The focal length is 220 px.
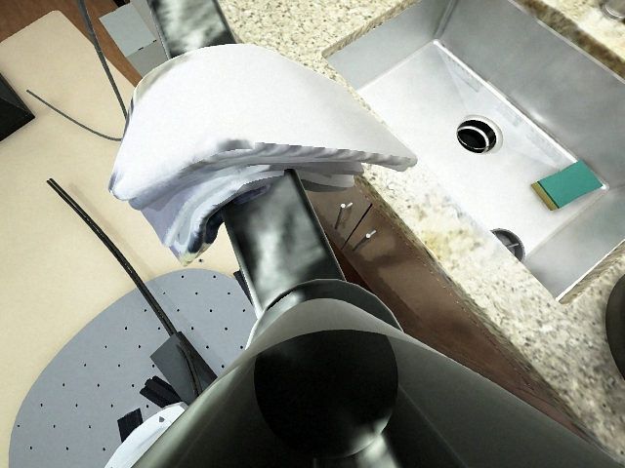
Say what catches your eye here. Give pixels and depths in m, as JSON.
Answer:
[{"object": "brown cabinet door", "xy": [437, 308], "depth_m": 0.483}, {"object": "white cloth", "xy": [252, 108], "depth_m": 0.049}, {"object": "green sponge", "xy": [564, 186], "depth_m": 0.457}]

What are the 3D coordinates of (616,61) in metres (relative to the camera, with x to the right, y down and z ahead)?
(0.521, -0.295, 0.377)

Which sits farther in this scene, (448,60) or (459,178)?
(448,60)

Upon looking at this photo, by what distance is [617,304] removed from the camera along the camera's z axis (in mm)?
266

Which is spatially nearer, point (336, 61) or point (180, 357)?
point (180, 357)

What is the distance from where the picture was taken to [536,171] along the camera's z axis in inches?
19.23

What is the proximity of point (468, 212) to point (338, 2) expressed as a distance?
0.446m

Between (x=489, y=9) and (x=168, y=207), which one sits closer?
(x=168, y=207)

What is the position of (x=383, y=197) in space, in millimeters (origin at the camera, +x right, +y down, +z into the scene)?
(104, -54, 323)

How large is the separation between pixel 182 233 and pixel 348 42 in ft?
1.635

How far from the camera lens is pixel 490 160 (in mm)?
500

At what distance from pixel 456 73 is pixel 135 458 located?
0.919 meters

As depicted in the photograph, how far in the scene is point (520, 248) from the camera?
42.9cm

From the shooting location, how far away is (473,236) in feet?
1.006

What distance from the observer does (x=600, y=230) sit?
1.217 feet

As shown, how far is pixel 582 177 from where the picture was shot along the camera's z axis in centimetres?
46.0

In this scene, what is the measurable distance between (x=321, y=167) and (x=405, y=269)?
1.608 feet

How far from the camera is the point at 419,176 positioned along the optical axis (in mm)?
328
